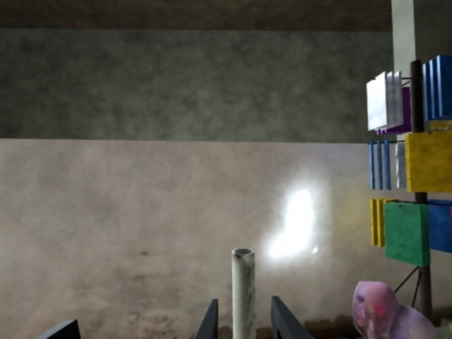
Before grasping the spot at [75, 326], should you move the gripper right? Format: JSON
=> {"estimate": false}
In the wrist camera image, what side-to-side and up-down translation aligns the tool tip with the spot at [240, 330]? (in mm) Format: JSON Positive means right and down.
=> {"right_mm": -1, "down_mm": 34}
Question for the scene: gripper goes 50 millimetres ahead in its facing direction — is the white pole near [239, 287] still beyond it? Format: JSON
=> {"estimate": false}
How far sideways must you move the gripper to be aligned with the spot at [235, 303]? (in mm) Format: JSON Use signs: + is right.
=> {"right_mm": -4}
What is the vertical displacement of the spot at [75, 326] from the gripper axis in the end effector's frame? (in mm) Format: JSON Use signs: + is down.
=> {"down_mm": 118}
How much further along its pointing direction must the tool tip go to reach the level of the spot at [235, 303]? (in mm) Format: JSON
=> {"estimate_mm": 19}
